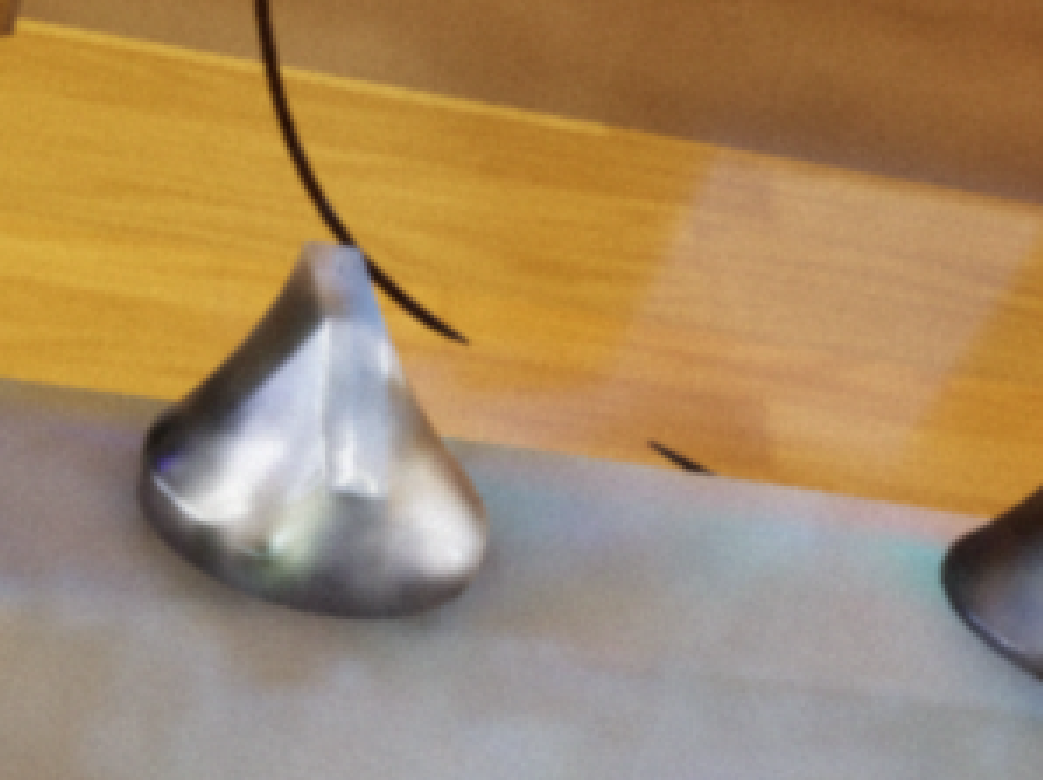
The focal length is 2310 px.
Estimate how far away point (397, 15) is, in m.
1.743
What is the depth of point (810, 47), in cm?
183.7
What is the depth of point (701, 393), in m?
1.576
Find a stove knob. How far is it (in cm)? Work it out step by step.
Location: (376, 512)
Endpoints: (154, 531), (419, 401)
Size in pixels = sqrt((419 - 154)^2 + (531 - 401)^2) = 295 px
Physical size: about 3.9 cm
Depth = focal length * physical size / size in pixels = 2310 * 3.9 / 295 = 30.5 cm
